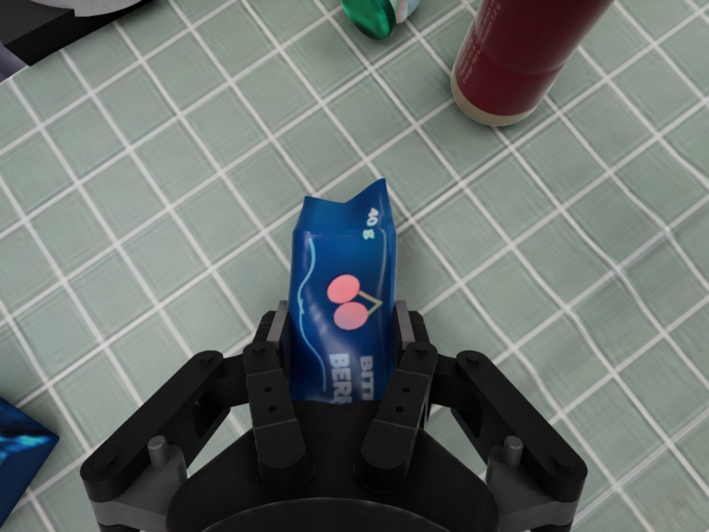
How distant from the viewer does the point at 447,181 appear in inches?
10.45

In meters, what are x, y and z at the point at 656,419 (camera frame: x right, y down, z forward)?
(0.170, 0.087, 0.244)

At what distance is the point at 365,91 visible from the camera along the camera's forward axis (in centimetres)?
27.5

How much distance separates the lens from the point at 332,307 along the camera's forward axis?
18.5cm

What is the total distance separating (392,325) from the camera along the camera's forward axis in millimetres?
193

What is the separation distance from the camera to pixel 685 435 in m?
0.242

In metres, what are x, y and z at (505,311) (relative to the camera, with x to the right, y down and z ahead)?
(0.088, 0.027, 0.253)

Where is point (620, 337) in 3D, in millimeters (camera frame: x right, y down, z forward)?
(154, 41, 250)

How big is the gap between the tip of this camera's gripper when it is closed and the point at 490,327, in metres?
0.098

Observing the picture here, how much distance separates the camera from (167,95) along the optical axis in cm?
27.7

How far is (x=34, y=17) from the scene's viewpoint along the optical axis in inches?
10.37

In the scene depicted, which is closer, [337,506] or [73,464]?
[337,506]

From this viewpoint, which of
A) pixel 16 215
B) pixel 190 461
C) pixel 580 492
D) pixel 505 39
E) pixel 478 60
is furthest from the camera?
pixel 16 215

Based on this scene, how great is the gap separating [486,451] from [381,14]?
0.234m

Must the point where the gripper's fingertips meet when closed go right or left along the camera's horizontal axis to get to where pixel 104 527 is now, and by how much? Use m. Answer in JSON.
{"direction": "left", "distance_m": 0.062}

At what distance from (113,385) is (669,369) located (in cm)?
32.2

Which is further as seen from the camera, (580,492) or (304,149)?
(304,149)

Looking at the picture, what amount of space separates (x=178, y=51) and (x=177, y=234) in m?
0.122

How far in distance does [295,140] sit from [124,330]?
15.3 cm

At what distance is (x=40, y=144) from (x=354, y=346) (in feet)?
0.801

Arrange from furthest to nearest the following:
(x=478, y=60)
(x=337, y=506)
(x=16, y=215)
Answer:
(x=16, y=215) → (x=478, y=60) → (x=337, y=506)

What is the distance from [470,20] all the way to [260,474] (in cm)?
29.0

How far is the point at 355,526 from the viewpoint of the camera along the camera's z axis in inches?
2.88

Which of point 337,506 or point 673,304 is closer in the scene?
point 337,506

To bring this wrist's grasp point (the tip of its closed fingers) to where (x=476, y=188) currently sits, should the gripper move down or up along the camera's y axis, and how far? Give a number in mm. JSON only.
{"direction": "up", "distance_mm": 74}

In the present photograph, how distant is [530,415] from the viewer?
0.132 m

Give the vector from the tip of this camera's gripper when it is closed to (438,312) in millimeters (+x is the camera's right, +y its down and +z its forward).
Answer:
(55, 1, 50)
